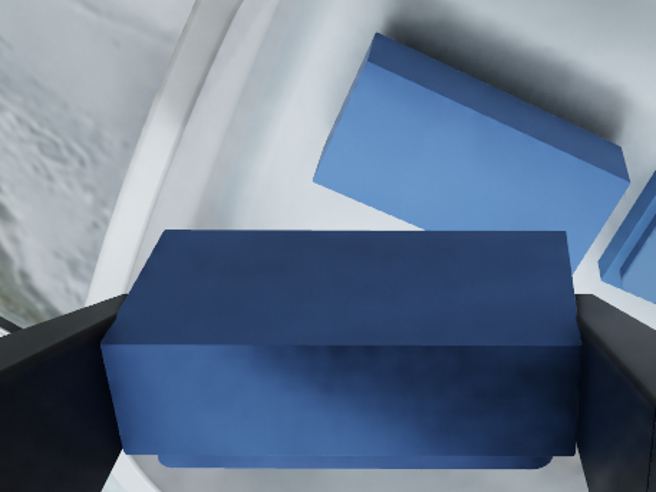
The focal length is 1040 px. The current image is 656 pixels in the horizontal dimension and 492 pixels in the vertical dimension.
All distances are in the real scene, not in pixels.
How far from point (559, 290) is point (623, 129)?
11.0cm

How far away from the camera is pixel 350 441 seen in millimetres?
147

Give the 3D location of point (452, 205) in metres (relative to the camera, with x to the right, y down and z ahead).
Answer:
(0.028, -0.009, 0.233)

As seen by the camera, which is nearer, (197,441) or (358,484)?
(197,441)

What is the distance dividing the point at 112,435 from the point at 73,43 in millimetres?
132

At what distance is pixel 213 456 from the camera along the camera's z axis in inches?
6.08

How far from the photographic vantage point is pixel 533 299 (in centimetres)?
14.5

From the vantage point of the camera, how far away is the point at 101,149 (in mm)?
269

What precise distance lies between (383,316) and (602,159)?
10.4 cm

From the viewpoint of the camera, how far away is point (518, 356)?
0.136m

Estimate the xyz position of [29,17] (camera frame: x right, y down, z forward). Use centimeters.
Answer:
(-6.8, -5.3, 25.4)

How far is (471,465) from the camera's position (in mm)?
150

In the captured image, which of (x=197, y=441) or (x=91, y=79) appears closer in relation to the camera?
(x=197, y=441)

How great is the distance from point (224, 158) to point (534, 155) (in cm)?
7.7

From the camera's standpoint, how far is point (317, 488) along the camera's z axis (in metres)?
0.255

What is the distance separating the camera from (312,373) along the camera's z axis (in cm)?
14.2

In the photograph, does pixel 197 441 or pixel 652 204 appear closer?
pixel 197 441
